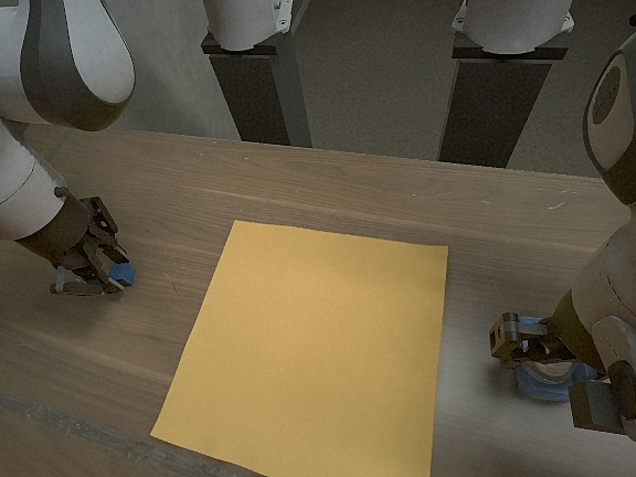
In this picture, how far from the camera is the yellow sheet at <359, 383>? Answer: 42.9 cm
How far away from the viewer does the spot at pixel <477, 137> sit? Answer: 81.7 cm
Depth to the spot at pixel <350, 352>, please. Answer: 44.7 cm
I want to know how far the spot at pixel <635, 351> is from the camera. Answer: 22.6 cm
